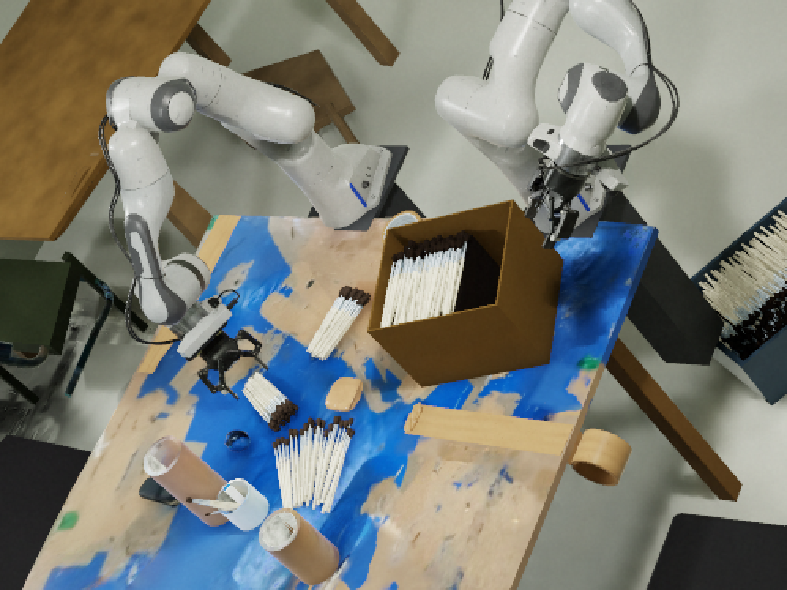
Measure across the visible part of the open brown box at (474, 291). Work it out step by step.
True size ≈ 39.5 cm
Endpoints: (370, 311), (561, 276)
Apparent size = √((561 − 370)² + (311 − 276)²) = 194 px
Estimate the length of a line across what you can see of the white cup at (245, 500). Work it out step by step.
True size ≈ 8.1 cm
Endpoints: (228, 518), (256, 490)
Apparent size = √((256 − 228)² + (518 − 490)²) = 40 px
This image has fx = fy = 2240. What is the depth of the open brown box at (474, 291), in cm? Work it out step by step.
Depth = focal length × true size / apparent size = 2240 × 39.5 / 194 = 456.1 cm
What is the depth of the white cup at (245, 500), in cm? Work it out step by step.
Depth = focal length × true size / apparent size = 2240 × 8.1 / 40 = 453.6 cm
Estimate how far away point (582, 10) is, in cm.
418.4
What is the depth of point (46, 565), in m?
4.950
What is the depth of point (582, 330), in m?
4.452
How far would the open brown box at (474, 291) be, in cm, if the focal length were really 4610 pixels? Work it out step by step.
Depth = focal length × true size / apparent size = 4610 × 39.5 / 194 = 938.6 cm
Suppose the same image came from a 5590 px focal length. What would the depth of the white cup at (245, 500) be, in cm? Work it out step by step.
Depth = focal length × true size / apparent size = 5590 × 8.1 / 40 = 1132.0 cm
